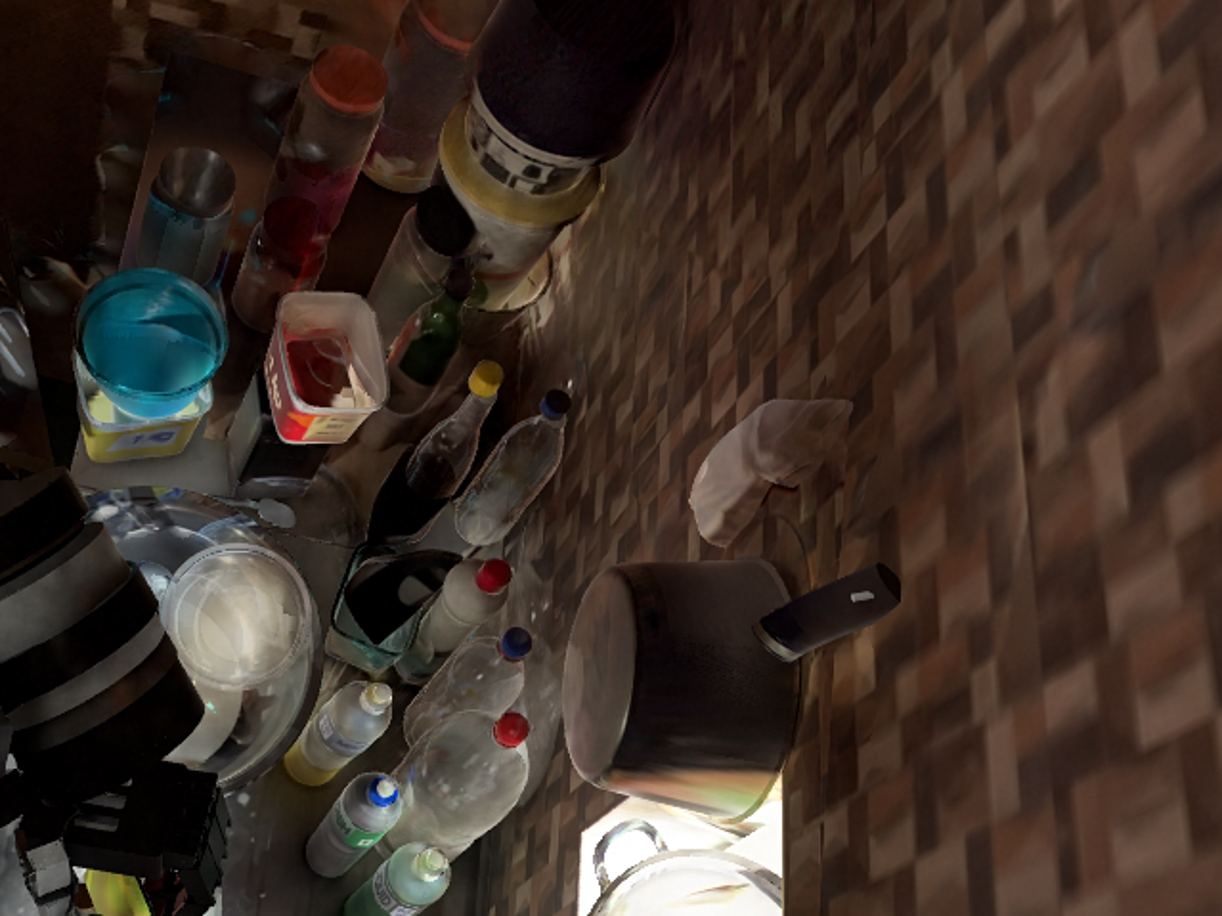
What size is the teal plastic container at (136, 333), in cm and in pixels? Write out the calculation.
Physical size: about 16.2 cm
Edge pixels: (118, 271), (187, 405)
Size in pixels = sqrt((187 - 118)^2 + (405 - 271)^2) = 151 px
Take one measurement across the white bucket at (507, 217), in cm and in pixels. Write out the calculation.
Physical size: about 16.3 cm
Edge pixels: (430, 179), (552, 244)
Size in pixels = sqrt((552 - 430)^2 + (244 - 179)^2) = 138 px
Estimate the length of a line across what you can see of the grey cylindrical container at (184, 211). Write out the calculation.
Physical size: about 9.8 cm
Edge pixels: (147, 200), (229, 225)
Size in pixels = sqrt((229 - 147)^2 + (225 - 200)^2) = 86 px
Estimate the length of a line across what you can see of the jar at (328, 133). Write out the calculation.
Physical size: about 10.1 cm
Edge pixels: (289, 120), (368, 147)
Size in pixels = sqrt((368 - 289)^2 + (147 - 120)^2) = 83 px
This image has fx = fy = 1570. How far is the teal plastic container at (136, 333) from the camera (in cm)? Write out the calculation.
Depth = focal length * physical size / size in pixels = 1570 * 16.2 / 151 = 168.4 cm
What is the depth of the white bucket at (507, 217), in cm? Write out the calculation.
Depth = focal length * physical size / size in pixels = 1570 * 16.3 / 138 = 185.4 cm
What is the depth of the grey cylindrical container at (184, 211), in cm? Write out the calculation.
Depth = focal length * physical size / size in pixels = 1570 * 9.8 / 86 = 178.9 cm
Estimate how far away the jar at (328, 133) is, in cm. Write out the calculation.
Depth = focal length * physical size / size in pixels = 1570 * 10.1 / 83 = 191.0 cm
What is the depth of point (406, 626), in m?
1.78
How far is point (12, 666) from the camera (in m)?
0.94
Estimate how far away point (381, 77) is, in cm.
184.9
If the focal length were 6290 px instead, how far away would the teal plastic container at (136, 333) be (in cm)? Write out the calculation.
Depth = focal length * physical size / size in pixels = 6290 * 16.2 / 151 = 674.8 cm
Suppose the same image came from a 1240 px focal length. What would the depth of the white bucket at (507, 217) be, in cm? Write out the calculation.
Depth = focal length * physical size / size in pixels = 1240 * 16.3 / 138 = 146.5 cm
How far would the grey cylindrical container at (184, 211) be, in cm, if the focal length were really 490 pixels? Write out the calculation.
Depth = focal length * physical size / size in pixels = 490 * 9.8 / 86 = 55.8 cm
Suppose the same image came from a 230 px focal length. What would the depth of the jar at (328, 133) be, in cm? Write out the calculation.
Depth = focal length * physical size / size in pixels = 230 * 10.1 / 83 = 28.0 cm
